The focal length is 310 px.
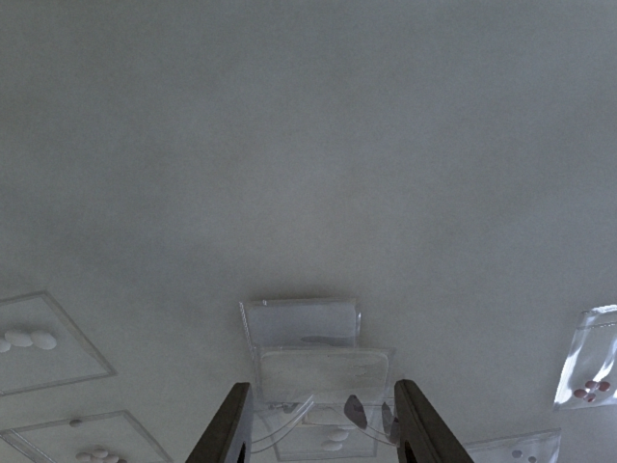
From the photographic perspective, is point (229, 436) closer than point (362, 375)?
Yes

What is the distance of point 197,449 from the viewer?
0.230 feet

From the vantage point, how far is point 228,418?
0.080 m

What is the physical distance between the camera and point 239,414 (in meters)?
0.081

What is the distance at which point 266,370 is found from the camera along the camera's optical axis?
0.099 m

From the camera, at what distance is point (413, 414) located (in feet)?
0.264

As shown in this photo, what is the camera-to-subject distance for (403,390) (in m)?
0.090

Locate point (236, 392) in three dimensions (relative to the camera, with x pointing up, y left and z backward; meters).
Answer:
(-0.046, 0.021, -0.090)

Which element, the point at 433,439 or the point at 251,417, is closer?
the point at 433,439

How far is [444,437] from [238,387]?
0.056 m

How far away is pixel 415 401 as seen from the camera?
0.279ft

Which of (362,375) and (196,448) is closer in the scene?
(196,448)

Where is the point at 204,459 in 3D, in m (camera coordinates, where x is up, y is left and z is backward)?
(-0.049, 0.022, -0.067)

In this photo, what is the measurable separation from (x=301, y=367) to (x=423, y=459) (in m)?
0.040

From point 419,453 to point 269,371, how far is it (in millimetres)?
47

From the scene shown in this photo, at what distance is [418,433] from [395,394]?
0.021m

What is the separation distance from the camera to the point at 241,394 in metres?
0.089

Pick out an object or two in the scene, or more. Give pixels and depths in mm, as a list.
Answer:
- clear packet (382, 425): 93 mm
